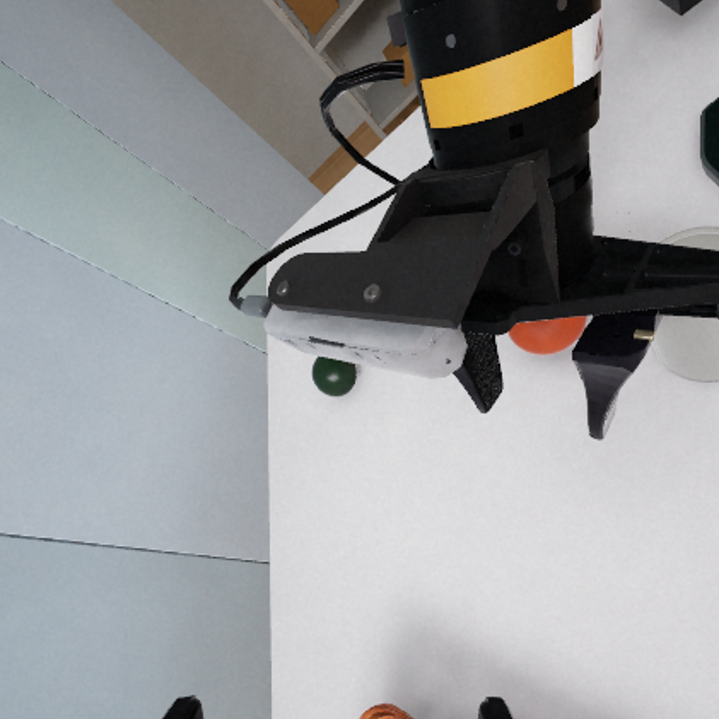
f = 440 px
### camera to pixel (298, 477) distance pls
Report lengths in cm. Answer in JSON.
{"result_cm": 54.8}

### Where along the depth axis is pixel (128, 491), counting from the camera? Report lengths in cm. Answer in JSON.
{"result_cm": 58.1}

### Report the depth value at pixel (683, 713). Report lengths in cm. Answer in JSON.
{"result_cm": 24.2}

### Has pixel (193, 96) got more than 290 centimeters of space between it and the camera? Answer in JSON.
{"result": false}

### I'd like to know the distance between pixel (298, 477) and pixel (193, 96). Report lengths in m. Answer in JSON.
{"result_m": 1.088}

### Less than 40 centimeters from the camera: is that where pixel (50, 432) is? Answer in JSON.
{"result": false}

